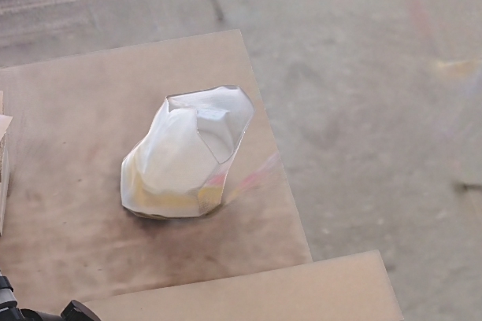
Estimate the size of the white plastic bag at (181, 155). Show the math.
Actual size: about 29.1 cm
Edge pixels: (157, 219), (207, 89)
Size in the image = sqrt((207 - 157)^2 + (219 - 89)^2) = 139 px
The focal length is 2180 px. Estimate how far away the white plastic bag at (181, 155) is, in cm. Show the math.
Distance = focal length * actual size / size in the image = 2180 * 29.1 / 139 = 456.4 cm
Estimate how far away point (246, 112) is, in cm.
452.4
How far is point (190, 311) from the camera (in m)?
4.37
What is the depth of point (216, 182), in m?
4.50
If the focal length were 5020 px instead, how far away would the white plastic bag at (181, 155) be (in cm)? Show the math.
Distance = focal length * actual size / size in the image = 5020 * 29.1 / 139 = 1050.9 cm
